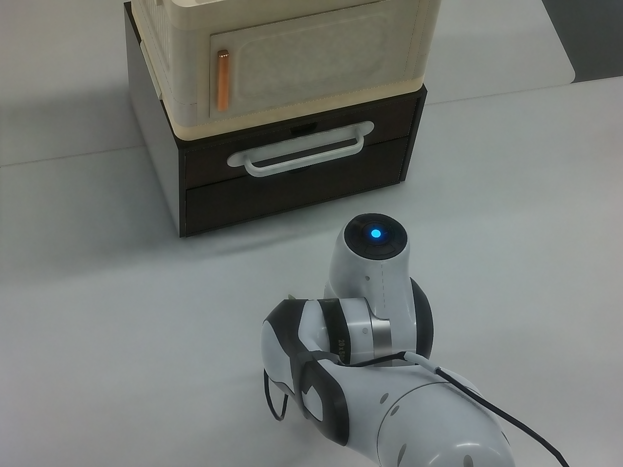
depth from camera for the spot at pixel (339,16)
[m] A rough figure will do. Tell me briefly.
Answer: Approximately 1.5 m.
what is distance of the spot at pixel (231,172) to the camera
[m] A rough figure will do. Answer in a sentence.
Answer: That's 1.6 m.
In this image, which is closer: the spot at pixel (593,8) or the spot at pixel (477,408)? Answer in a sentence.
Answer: That's the spot at pixel (477,408).
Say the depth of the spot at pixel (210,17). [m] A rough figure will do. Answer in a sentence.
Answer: The spot at pixel (210,17) sits about 1.4 m away.
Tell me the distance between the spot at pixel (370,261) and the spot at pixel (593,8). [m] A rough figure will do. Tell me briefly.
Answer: Around 1.5 m.
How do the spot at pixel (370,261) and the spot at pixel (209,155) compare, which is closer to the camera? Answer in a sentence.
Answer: That's the spot at pixel (370,261).
